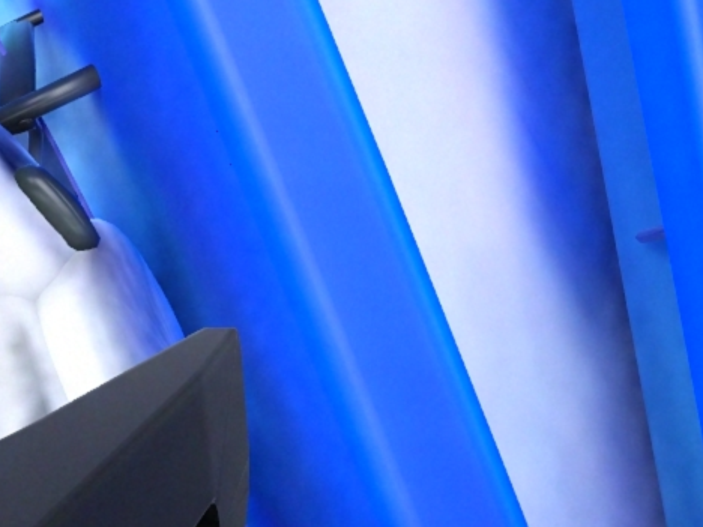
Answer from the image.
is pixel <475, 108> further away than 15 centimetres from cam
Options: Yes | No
Yes
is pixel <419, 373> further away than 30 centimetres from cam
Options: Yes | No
No
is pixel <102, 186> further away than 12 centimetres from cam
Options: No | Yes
Yes
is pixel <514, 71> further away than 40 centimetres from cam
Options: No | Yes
No
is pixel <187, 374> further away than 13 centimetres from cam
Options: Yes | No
No
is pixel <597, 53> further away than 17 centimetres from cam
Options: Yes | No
Yes
